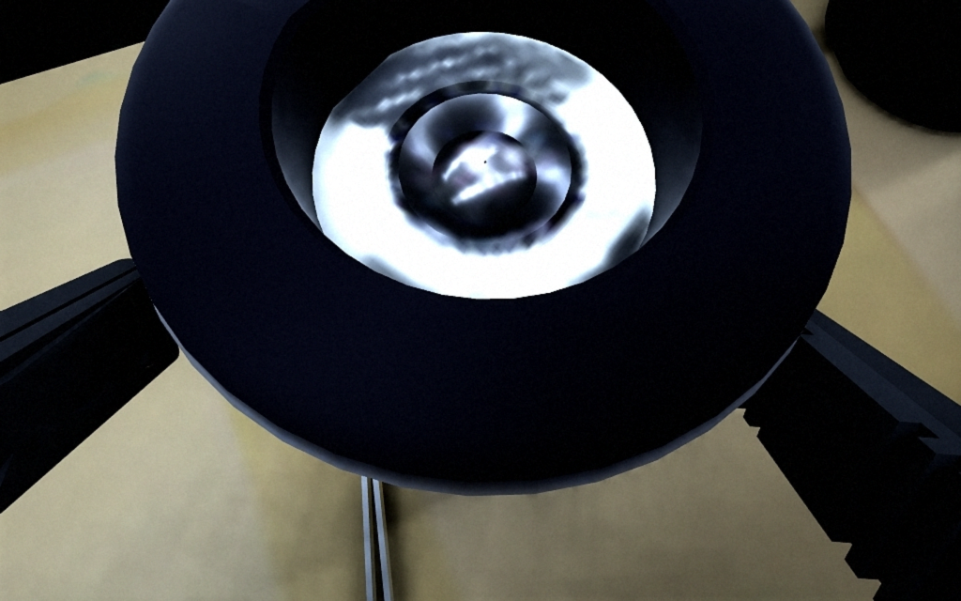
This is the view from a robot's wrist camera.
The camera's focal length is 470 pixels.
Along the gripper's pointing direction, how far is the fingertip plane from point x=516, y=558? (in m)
0.031
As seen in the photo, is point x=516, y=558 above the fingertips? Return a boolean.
False
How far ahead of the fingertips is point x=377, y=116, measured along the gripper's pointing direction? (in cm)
1.7
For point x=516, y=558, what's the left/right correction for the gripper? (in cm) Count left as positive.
-1.2
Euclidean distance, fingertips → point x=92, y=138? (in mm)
186
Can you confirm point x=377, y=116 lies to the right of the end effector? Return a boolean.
False
